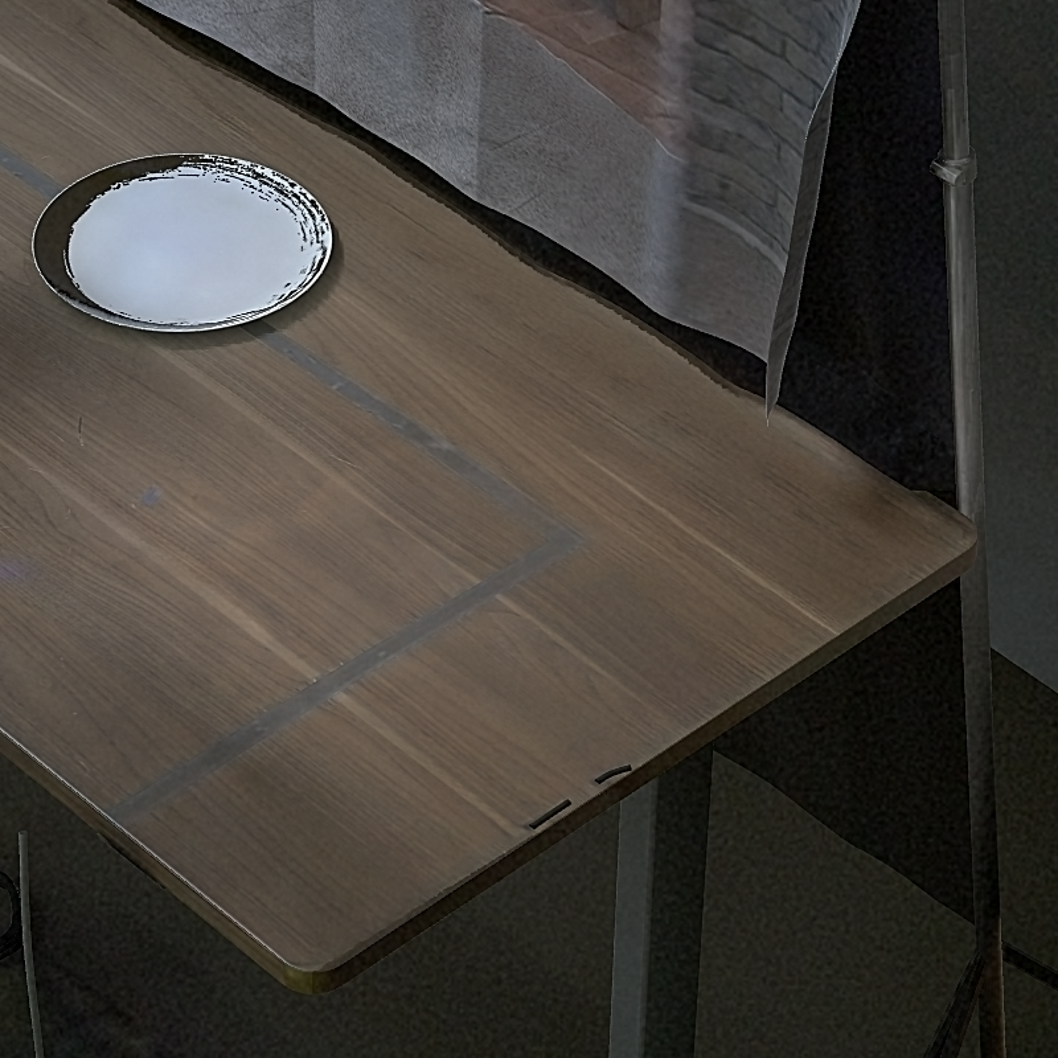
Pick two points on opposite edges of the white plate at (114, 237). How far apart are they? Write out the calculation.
Actual size ≈ 26.1 cm
Edge pixels: (32, 242), (331, 242)
Size in the image = 331 − 32 = 299 px
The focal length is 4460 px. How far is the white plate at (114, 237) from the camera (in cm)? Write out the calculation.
Distance from the camera = focal length × actual size / size in the image = 4460 × 26.1 / 299 = 389.3 cm
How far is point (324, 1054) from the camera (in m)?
4.359
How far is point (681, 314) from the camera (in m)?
3.720
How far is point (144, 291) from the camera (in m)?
3.854
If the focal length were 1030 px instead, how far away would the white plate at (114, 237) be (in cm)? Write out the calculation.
Distance from the camera = focal length × actual size / size in the image = 1030 × 26.1 / 299 = 89.9 cm
